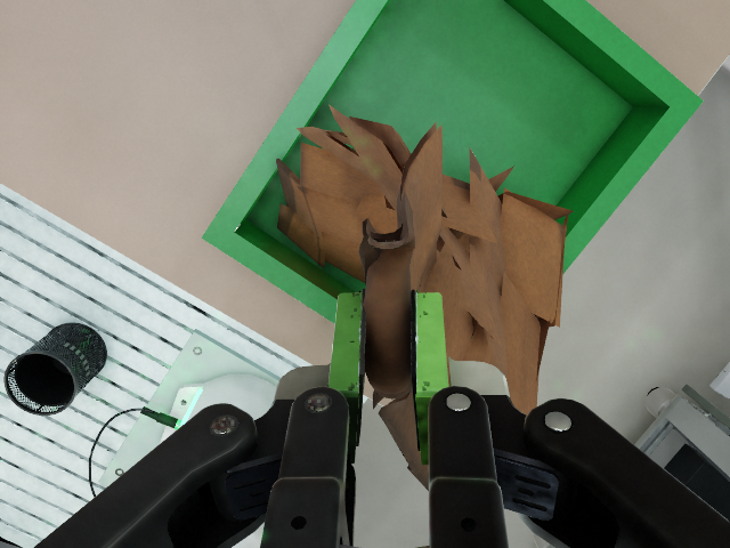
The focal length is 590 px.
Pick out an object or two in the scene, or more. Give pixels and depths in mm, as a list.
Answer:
- mesh pen cup [53,375]: 775 mm

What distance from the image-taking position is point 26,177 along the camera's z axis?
594 mm

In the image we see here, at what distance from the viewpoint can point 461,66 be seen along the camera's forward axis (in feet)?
1.903

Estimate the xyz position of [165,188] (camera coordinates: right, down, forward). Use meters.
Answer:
(-0.204, -0.087, 0.603)

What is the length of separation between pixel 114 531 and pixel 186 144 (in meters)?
0.542

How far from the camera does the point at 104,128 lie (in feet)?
1.918

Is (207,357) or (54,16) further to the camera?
(207,357)

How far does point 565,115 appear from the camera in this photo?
59.7cm

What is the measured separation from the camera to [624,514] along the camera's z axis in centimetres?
9.7

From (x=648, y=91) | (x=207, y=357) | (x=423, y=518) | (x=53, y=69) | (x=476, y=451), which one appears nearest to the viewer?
(x=476, y=451)

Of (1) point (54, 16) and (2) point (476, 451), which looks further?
(1) point (54, 16)

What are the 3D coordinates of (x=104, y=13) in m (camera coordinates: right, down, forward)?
(-0.246, -0.246, 0.557)

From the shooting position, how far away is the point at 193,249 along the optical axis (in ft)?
2.038

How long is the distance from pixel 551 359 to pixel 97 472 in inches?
47.58

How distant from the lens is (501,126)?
1.959 feet

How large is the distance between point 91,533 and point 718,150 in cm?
173.7

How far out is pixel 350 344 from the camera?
139 millimetres

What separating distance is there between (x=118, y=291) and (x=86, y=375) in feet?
0.369
